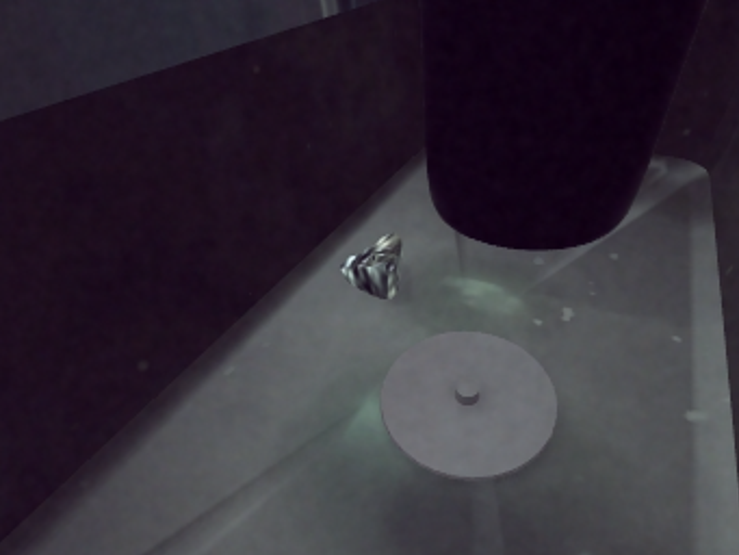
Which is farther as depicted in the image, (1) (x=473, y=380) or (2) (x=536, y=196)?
(2) (x=536, y=196)

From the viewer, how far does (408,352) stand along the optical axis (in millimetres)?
279

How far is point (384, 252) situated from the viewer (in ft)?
1.062

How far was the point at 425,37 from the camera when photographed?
0.328 meters

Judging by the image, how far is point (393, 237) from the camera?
338mm

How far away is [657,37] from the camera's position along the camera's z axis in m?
0.251

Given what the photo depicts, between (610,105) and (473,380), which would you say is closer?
(473,380)

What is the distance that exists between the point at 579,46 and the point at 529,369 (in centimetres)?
20.1

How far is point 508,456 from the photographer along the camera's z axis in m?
0.209

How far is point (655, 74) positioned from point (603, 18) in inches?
2.38

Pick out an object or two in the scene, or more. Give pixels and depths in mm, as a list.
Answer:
- crumpled foil [378, 259]: 310 mm
- grey disc [449, 397]: 246 mm
- dark container [566, 57]: 257 mm

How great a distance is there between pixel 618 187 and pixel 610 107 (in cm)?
7.1

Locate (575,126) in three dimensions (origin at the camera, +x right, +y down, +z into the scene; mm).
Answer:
(144, -101, 279)

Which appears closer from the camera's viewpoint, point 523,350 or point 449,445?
point 449,445

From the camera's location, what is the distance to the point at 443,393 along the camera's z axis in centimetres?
24.9

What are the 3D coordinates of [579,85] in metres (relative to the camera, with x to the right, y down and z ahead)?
(0.138, -0.121, 0.264)

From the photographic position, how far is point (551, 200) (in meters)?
0.314

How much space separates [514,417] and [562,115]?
0.202 m
